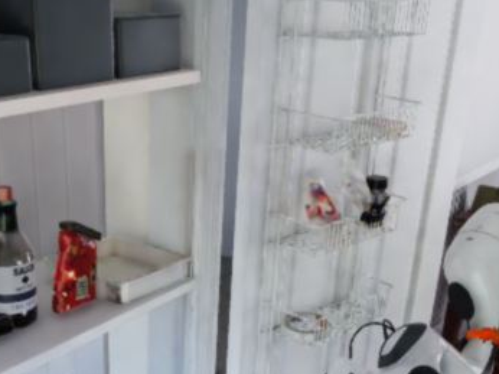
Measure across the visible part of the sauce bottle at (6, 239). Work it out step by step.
Actual span ~ 21.4 cm
Edge pixels: (4, 185), (11, 318)
Apparent span = sqrt((11 - 4)**2 + (318 - 185)**2) = 133 px
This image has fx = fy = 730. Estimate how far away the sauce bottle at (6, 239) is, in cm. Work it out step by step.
Distance from the camera = focal length * actual span / apparent span = 730 * 21.4 / 133 = 117.5 cm
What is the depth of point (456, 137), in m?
1.778
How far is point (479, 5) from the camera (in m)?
1.663
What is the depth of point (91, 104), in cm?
145.6
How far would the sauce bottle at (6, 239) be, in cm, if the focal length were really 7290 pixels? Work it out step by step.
Distance from the camera = focal length * actual span / apparent span = 7290 * 21.4 / 133 = 1173.0 cm
